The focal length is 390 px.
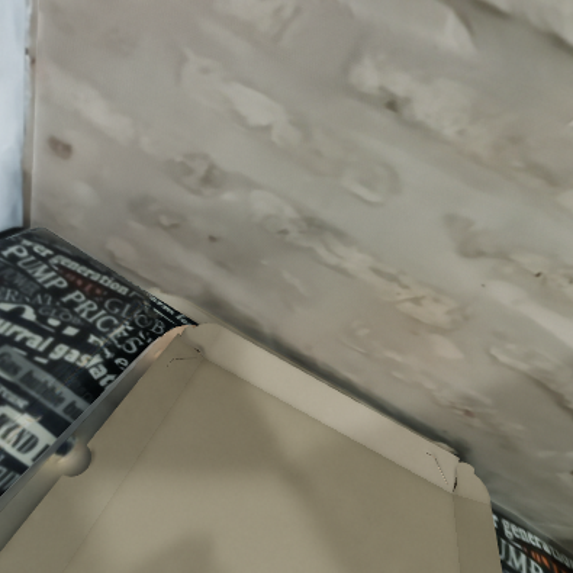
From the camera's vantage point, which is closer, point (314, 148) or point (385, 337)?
point (314, 148)

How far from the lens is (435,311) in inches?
16.91

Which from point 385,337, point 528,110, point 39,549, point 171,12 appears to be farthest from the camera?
point 385,337

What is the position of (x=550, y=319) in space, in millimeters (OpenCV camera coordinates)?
(263, 33, 393)

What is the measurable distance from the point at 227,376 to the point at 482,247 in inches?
12.06

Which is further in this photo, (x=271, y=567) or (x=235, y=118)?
(x=235, y=118)

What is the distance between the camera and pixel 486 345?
1.408 ft

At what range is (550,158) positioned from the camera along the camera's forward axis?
1.077 ft

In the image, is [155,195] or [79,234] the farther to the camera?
[79,234]

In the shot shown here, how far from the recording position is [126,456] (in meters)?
0.345

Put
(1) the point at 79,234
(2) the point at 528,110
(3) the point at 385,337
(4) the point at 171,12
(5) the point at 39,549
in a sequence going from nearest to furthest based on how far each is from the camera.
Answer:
1. (5) the point at 39,549
2. (2) the point at 528,110
3. (4) the point at 171,12
4. (3) the point at 385,337
5. (1) the point at 79,234

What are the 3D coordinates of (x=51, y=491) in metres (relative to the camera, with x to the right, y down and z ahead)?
(-0.181, 0.157, 0.298)

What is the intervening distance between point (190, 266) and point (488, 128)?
0.369m

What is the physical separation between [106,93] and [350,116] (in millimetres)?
283

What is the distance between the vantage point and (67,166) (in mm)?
506

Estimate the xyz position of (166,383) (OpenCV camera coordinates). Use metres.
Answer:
(-0.127, 0.102, 0.408)

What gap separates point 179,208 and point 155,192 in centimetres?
3.6

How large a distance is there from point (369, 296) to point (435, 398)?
0.159 meters

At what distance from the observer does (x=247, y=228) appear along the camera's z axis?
459 millimetres

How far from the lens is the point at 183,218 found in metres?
0.483

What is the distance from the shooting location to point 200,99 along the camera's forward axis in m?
0.403

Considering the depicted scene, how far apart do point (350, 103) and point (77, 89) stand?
323 mm

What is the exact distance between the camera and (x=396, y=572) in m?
0.373
